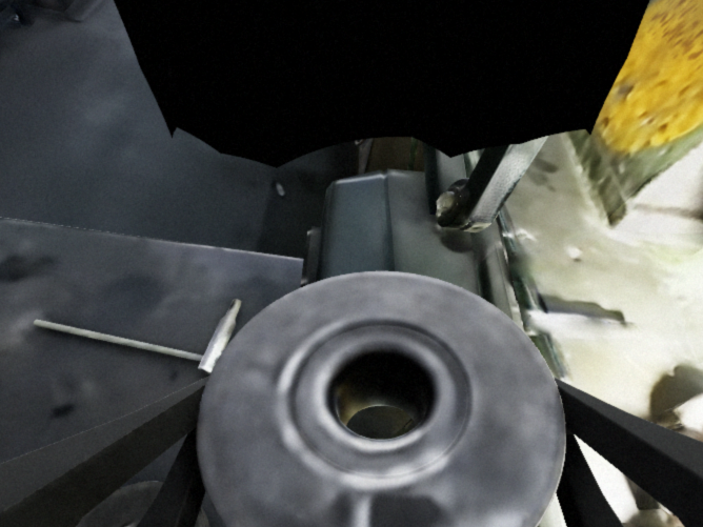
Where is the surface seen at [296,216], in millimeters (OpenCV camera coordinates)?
(-171, -134, 1396)

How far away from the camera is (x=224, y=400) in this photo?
0.107 metres

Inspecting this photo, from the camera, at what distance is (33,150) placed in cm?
137.5

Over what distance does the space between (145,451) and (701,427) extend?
0.299 meters

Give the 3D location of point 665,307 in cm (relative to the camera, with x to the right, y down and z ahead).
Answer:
(26.8, 4.1, 32.0)

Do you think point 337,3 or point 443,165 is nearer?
point 337,3

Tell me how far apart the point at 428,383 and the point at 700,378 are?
0.305m

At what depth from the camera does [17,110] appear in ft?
4.848

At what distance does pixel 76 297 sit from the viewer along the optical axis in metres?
0.467

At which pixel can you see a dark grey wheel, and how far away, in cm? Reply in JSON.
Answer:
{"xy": [304, 361], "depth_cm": 11.6}

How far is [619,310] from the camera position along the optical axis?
0.311m

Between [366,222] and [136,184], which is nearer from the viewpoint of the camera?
[366,222]

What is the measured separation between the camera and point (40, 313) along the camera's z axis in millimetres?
447

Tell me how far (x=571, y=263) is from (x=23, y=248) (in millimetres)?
582

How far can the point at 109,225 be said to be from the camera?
123.9 cm

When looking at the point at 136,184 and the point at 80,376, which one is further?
the point at 136,184

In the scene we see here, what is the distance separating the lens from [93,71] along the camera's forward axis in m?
1.694

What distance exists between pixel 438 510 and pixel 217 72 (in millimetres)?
93
